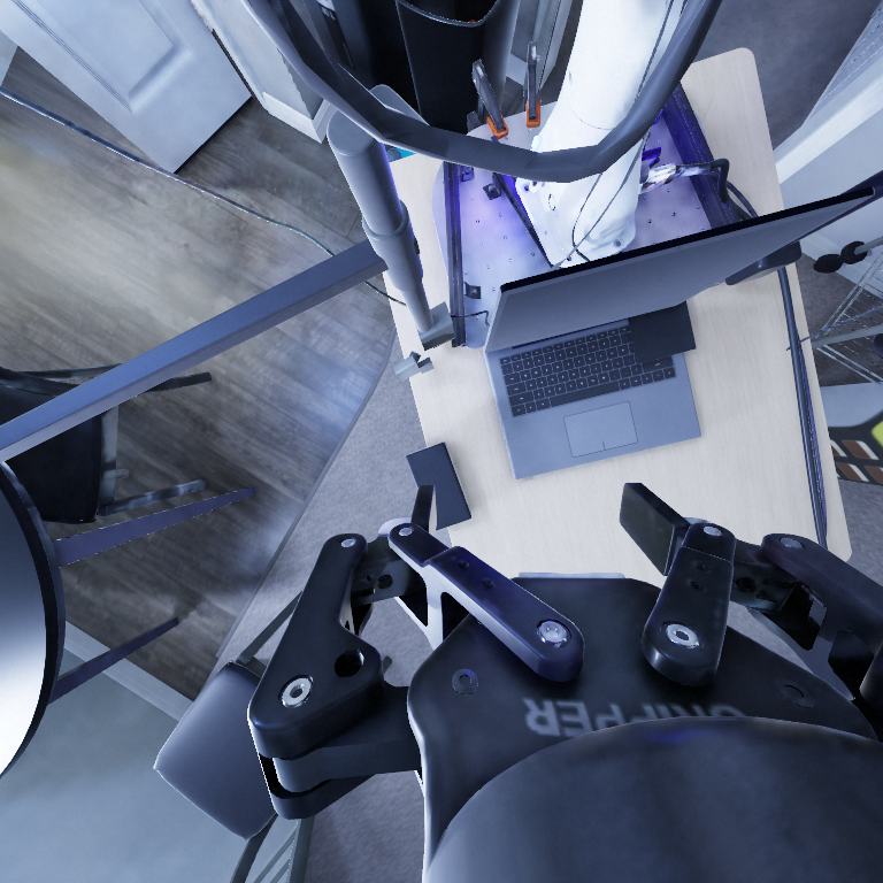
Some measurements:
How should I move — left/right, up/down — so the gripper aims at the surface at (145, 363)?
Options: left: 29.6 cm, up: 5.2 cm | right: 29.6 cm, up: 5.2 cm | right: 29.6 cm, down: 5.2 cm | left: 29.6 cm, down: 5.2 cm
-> left: 29.6 cm, up: 5.2 cm
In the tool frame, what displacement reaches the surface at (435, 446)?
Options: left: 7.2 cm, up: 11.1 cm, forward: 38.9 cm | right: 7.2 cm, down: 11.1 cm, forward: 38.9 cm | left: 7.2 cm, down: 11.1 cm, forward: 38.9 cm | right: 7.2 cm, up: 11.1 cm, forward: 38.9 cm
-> left: 7.2 cm, down: 11.1 cm, forward: 38.9 cm
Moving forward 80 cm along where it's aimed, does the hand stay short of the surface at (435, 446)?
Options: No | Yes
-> No
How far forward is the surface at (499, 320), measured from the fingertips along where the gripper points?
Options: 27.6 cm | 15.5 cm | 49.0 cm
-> 27.6 cm
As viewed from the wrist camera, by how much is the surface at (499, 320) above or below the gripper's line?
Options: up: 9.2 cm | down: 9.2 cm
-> up: 9.2 cm
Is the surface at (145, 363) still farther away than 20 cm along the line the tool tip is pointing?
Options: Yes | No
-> No
